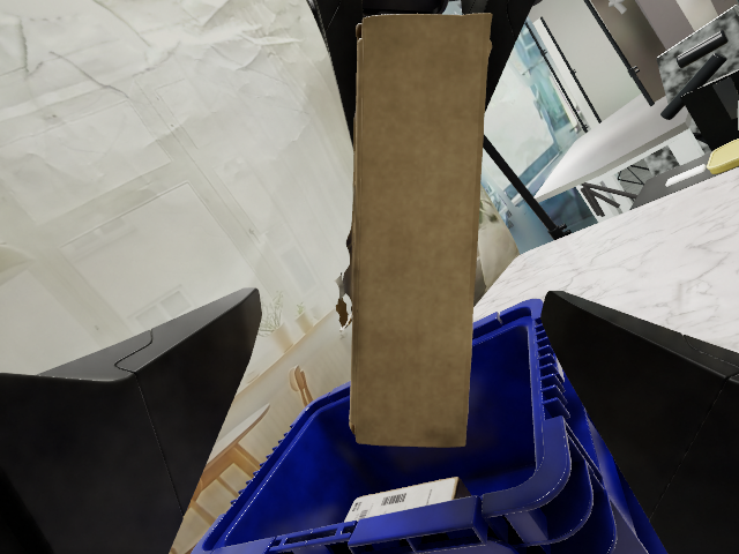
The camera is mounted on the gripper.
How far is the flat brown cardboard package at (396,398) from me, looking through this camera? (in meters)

0.094 meters.

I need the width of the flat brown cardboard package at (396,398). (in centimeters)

3.2 centimeters.

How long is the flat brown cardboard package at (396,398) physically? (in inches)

4.3 inches.

